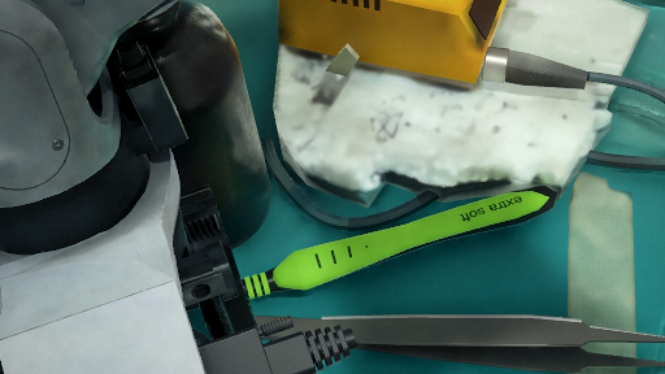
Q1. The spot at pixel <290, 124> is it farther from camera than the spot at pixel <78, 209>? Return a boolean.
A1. True

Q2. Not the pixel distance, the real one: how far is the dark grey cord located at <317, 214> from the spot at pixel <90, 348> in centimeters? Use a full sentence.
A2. The spot at pixel <90, 348> lies at a distance from the dark grey cord located at <317, 214> of about 18.7 cm.

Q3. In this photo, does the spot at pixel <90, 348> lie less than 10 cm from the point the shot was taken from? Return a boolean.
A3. False

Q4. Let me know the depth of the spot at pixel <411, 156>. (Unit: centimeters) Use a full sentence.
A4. Looking through the camera, the spot at pixel <411, 156> is about 43.1 cm away.

